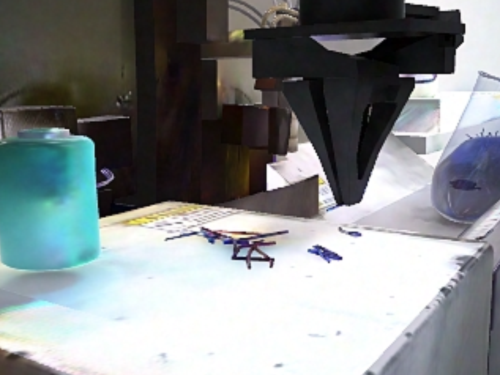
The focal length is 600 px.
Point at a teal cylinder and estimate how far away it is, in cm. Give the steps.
Position in the image: (60, 227)
Endpoints: (41, 129), (51, 270)
Apparent size = sqrt((51 - 41)^2 + (270 - 129)^2) = 141 px
Real size: about 7.2 cm
Distance = focal length * real size / apparent size = 600 * 7.2 / 141 = 30.6 cm
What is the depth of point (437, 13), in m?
0.389
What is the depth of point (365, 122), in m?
0.360
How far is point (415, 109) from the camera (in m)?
1.187
